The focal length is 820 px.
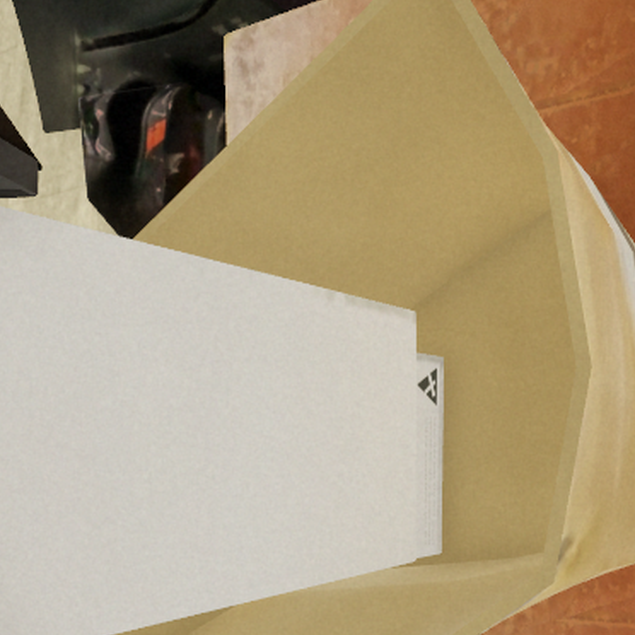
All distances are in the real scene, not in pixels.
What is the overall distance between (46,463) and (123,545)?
0.025m

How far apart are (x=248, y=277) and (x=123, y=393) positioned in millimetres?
49

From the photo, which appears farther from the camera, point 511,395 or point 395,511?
point 511,395

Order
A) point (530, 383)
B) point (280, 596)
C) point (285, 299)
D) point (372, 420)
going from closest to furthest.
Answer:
point (285, 299)
point (372, 420)
point (280, 596)
point (530, 383)

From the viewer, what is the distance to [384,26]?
0.699 feet

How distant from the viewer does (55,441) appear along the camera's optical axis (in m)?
0.162

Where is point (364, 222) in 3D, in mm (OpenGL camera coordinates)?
(17, 31, -285)

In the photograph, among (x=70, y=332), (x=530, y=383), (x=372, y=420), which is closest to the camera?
(x=70, y=332)

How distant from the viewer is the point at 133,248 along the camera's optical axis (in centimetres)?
18.3

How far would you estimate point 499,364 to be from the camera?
1.091 ft

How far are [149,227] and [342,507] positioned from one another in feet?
0.321

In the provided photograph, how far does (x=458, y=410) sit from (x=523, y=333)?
0.138 ft

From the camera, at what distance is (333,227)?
0.280m

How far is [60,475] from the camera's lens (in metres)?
0.162

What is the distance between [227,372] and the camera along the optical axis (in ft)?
0.661

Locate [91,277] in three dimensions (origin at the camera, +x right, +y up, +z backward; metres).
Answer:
(-0.045, 0.007, -0.174)

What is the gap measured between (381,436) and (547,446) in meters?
0.097

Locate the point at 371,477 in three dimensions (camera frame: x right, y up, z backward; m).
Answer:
(0.017, -0.049, -0.245)

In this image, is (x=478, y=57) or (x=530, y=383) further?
(x=530, y=383)

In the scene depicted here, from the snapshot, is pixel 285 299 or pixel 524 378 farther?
pixel 524 378

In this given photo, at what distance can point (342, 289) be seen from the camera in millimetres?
320

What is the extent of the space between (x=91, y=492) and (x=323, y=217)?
5.28 inches

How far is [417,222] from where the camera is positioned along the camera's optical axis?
0.978 ft
